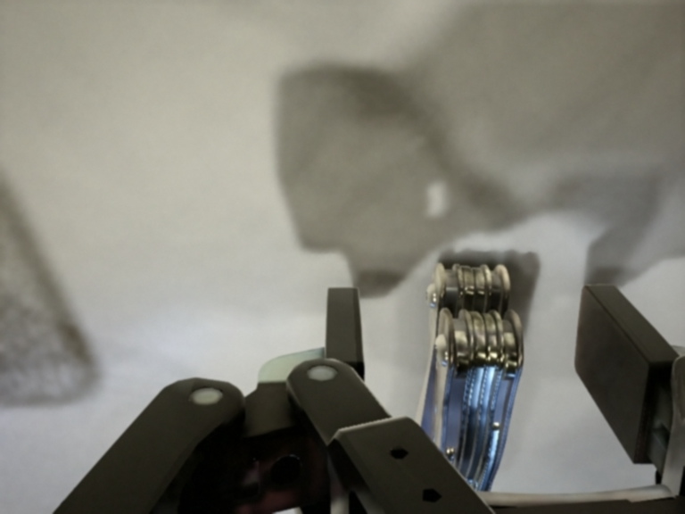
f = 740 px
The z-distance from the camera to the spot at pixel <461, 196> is 16.1 cm.
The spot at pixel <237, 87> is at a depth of 13.9 cm.
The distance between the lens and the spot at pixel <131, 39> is 13.2 cm.
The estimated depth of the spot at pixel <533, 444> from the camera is 24.4 cm.
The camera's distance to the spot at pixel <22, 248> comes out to 17.1 cm.
